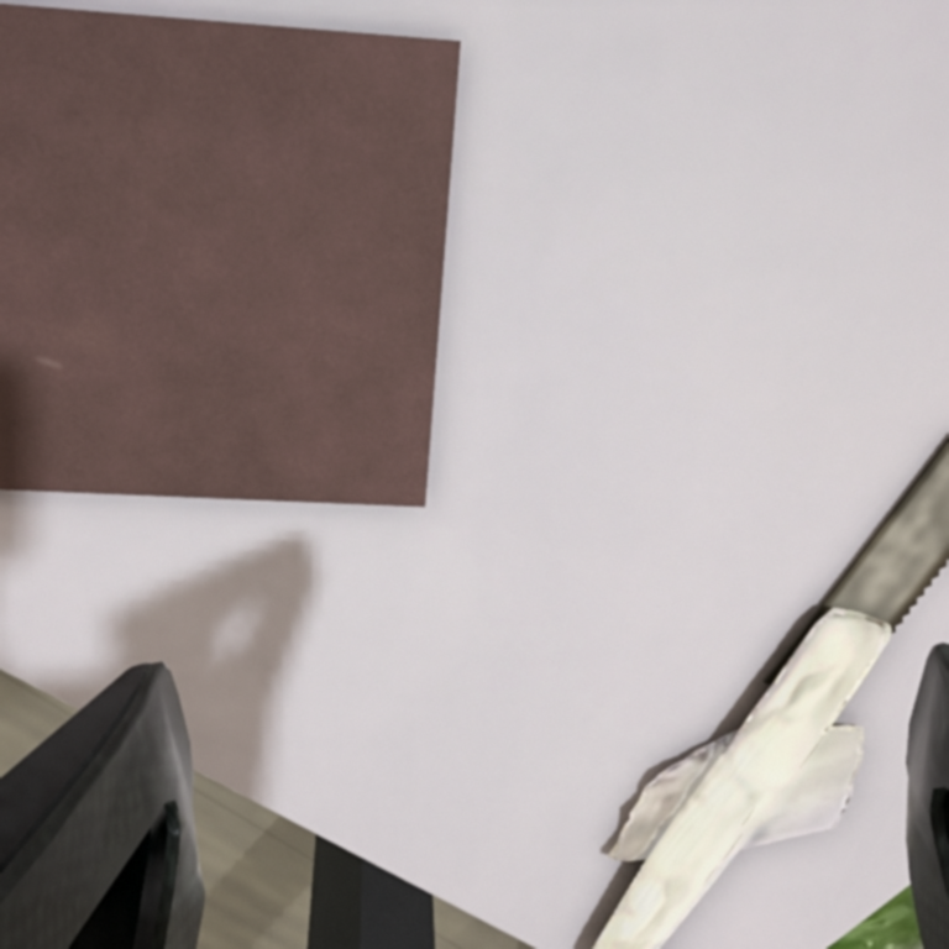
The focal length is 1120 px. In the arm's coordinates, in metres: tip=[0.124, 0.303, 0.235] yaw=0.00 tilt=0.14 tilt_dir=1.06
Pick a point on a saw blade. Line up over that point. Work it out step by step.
Saw blade: at (730, 781)
Spot straight below the gripper: (454, 255)
Error right in the image ≈ 0.065 m
Error up in the image ≈ -0.138 m
Image right, in the arm's axes = (cos(yaw), sin(yaw)) = (cos(0.00), sin(0.00)) = (1.000, 0.000)
Image up, in the arm's axes = (-sin(yaw), cos(yaw)) = (0.000, 1.000)
Move = error right × image right + error up × image up = 0.065 × (1.000, 0.000) + (-0.138) × (0.000, 1.000) = (0.065, -0.138) m
New position = tip + move = (0.124, 0.303) + (0.065, -0.138) = (0.189, 0.165) m
Distance to move = √(0.065² + (-0.138)²) = 0.153 m
Lined up already (within 0.02 m)? 0.153 ≥ 0.02, so no
